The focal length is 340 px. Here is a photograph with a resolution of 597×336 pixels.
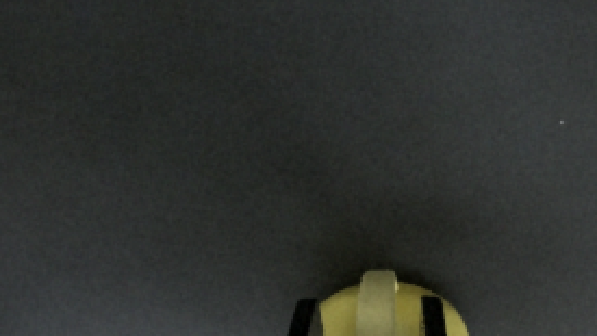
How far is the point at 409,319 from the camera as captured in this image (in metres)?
0.139

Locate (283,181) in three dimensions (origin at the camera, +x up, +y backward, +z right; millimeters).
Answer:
(-5, -148, -2)

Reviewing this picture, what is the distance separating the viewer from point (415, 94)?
114mm

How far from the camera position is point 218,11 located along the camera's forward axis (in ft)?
0.383

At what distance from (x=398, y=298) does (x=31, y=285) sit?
0.189 meters

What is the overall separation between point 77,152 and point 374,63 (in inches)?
4.77

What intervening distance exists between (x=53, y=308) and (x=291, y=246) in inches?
5.74

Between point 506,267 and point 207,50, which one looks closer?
point 207,50

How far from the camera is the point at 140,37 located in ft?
0.422

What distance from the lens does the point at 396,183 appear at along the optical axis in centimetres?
13.6

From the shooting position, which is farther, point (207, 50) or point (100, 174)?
point (100, 174)

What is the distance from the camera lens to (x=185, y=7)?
0.119m

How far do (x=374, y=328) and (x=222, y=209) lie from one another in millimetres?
87

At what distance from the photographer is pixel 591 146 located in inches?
4.15

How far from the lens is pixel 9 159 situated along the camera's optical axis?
0.564ft

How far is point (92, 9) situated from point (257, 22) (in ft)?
0.163

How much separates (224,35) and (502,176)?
0.371ft

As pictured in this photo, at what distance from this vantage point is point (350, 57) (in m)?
0.113

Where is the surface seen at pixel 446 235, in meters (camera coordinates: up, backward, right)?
(-0.031, -0.145, 0.069)

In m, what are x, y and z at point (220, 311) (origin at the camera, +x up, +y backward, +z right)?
(-0.079, -0.209, -0.037)
